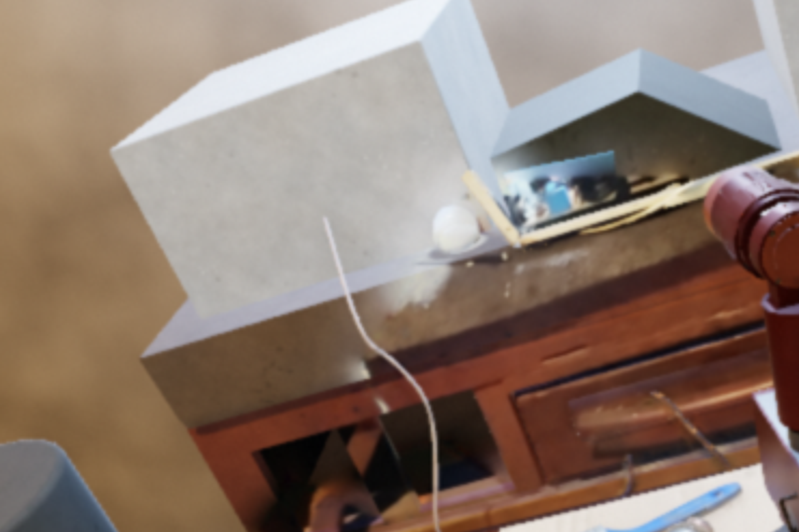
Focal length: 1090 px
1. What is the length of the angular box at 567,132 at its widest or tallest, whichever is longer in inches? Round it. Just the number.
12
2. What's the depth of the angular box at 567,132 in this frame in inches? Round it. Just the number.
42
